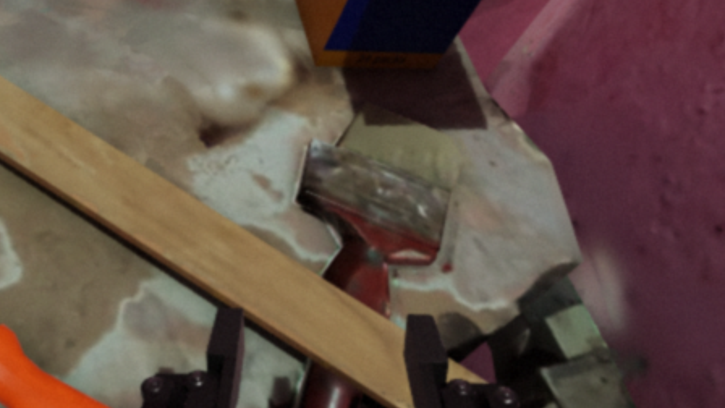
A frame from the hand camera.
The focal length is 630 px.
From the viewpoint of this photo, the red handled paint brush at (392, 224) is 36.3 centimeters away.
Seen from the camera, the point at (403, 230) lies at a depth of 36.4 centimeters.
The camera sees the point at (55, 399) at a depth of 24.2 centimeters.
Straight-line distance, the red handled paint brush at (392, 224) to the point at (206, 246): 11.0 centimeters.
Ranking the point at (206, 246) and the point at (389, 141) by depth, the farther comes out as the point at (389, 141).
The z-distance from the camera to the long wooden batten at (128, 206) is 29.9 centimeters.
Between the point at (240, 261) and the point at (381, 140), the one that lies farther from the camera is the point at (381, 140).
